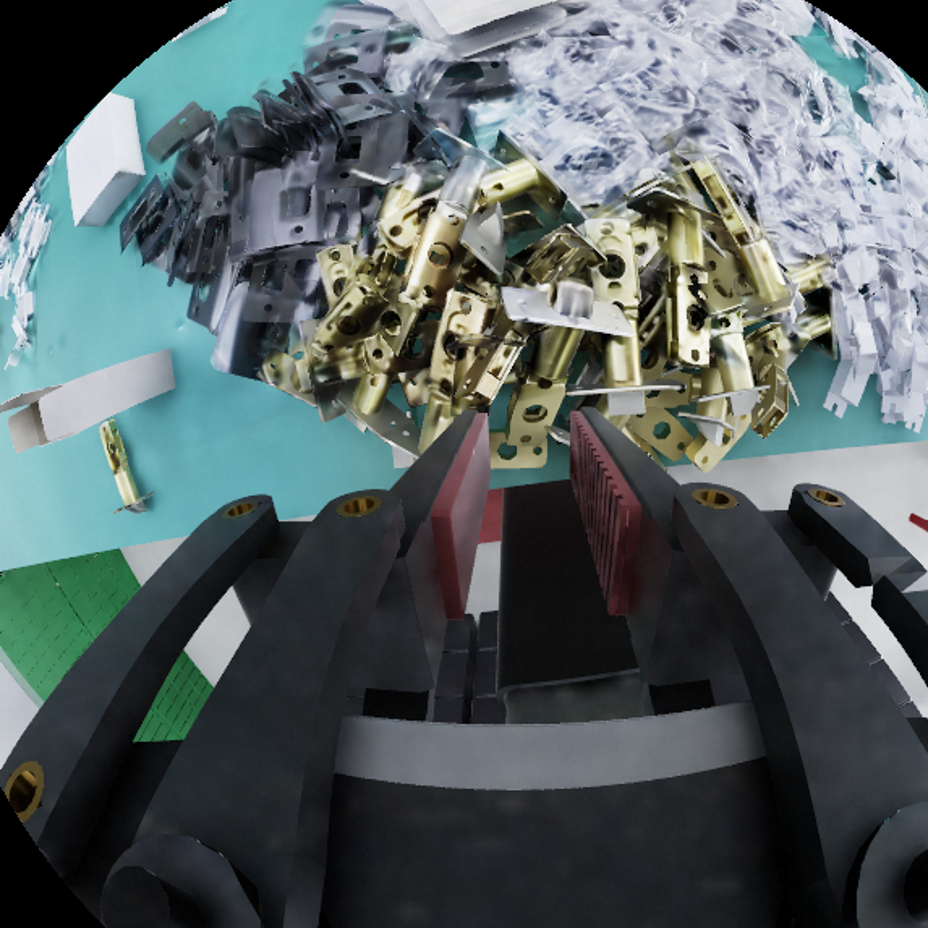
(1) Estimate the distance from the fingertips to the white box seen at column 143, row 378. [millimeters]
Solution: 300 mm.
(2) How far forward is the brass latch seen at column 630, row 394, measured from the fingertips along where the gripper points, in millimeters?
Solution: 72 mm.
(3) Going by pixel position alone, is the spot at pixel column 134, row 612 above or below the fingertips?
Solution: Below.
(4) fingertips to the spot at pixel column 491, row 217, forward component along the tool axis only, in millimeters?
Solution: 74 mm.
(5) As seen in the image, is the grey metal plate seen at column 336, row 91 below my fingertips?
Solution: No.
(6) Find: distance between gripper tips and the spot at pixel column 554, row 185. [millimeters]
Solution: 147 mm.
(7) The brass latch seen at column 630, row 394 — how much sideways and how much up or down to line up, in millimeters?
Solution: 50 mm right, 6 mm up.
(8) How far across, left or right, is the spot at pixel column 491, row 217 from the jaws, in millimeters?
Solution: 16 mm left.
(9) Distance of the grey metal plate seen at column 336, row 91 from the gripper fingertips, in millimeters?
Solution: 253 mm.
